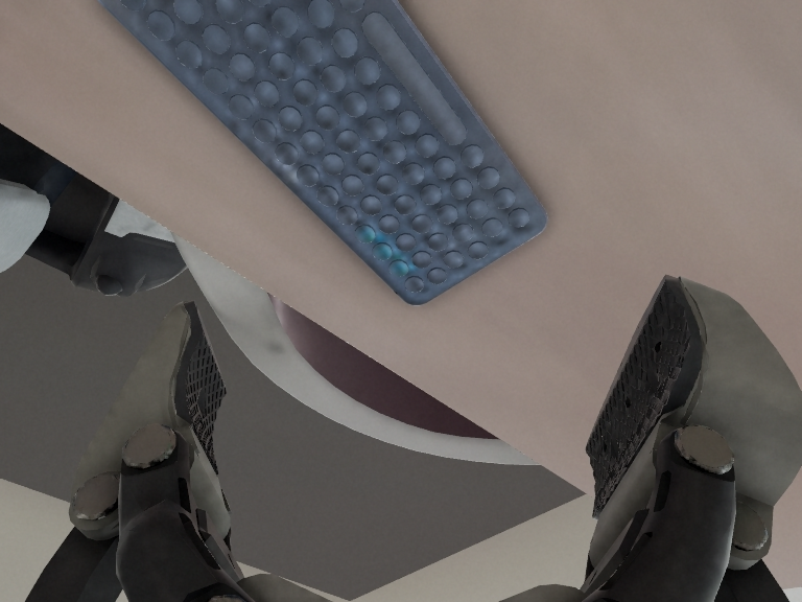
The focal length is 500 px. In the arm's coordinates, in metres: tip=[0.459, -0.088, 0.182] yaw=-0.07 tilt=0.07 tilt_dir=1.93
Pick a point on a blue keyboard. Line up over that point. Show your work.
Blue keyboard: at (400, 160)
Going straight down, the gripper lands at: (431, 82)
Gap right in the picture ≈ -0.017 m
Gap up in the picture ≈ -0.044 m
Picture right, in the arm's axes = (cos(yaw), sin(yaw)) = (cos(-0.07), sin(-0.07)) = (0.998, -0.070)
Picture up, in the arm's axes = (-sin(yaw), cos(yaw)) = (0.070, 0.998)
Move = gap right * picture right + gap up * picture up = -0.017 * (0.998, -0.070) + (-0.044) * (0.070, 0.998) = (-0.020, -0.043) m
Goal = tip + move = (0.459, -0.088) + (-0.020, -0.043) = (0.439, -0.131) m
Distance to move = sqrt((-0.020)^2 + (-0.043)^2) = 0.047 m
Lined up to begin with (within 0.02 m)? 0.047 >= 0.02, so no
